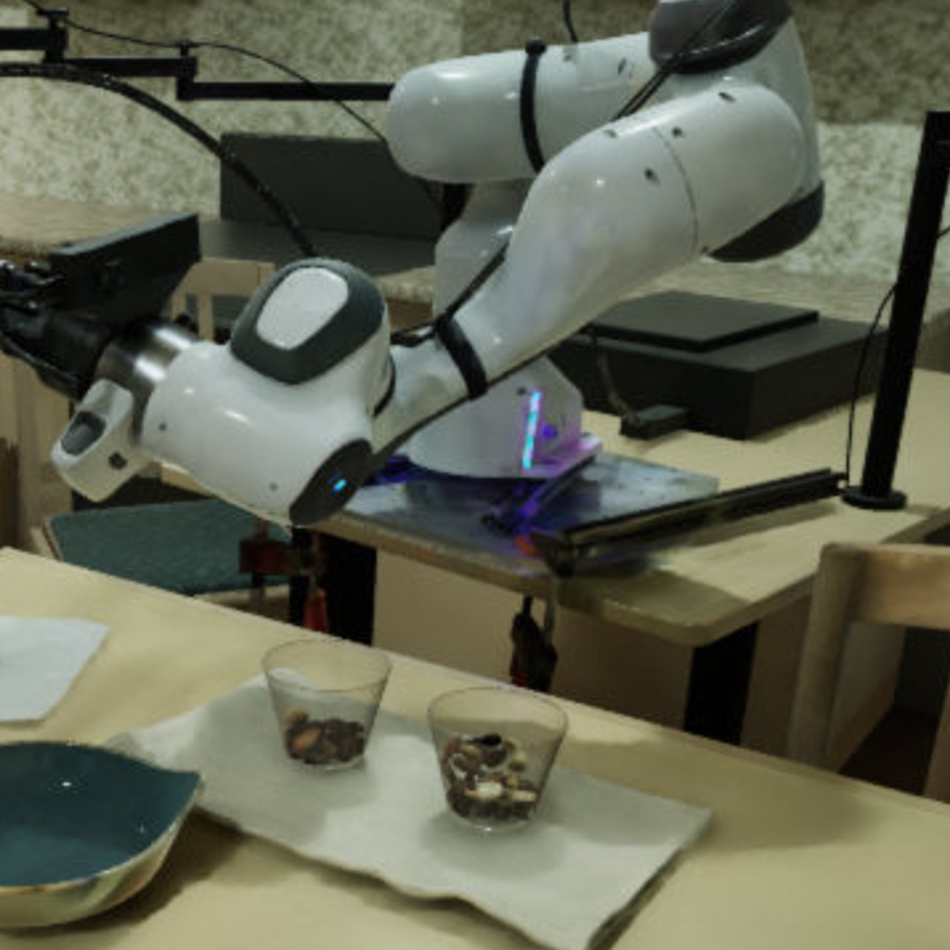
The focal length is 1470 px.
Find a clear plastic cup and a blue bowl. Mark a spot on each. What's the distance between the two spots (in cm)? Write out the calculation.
Clear plastic cup: pixel (500, 792), depth ≈ 90.7 cm
Blue bowl: pixel (14, 869), depth ≈ 87.8 cm
Offset across the image ≈ 29.7 cm
Depth offset = 90.7 - 87.8 = 2.9 cm
Straight-line distance = √(offset across the image² + depth offset²) = √(29.7² + 2.9²) = 29.8 cm
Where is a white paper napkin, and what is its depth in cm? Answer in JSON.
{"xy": [27, 654], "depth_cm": 119.5}
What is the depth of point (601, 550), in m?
1.371
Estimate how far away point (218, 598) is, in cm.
225.8
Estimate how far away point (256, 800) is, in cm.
96.1
